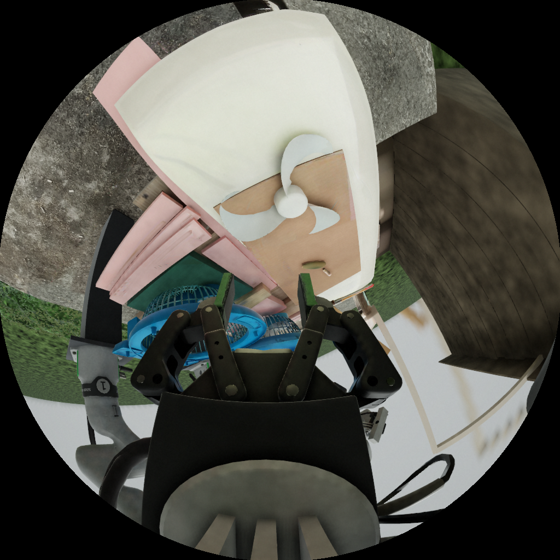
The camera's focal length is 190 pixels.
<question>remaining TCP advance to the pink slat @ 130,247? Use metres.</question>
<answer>~0.12 metres.</answer>
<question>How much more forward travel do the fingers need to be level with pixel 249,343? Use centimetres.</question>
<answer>~15 centimetres.</answer>
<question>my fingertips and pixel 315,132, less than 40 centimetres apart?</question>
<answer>Yes.</answer>
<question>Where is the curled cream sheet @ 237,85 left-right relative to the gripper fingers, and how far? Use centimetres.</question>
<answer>Left: 3 centimetres.</answer>
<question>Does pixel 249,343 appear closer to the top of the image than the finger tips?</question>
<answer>No.</answer>
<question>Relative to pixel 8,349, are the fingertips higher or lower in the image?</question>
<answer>Higher.</answer>
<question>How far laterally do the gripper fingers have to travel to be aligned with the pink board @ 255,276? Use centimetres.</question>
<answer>Left: 4 centimetres.</answer>
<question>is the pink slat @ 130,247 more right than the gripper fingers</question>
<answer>No.</answer>
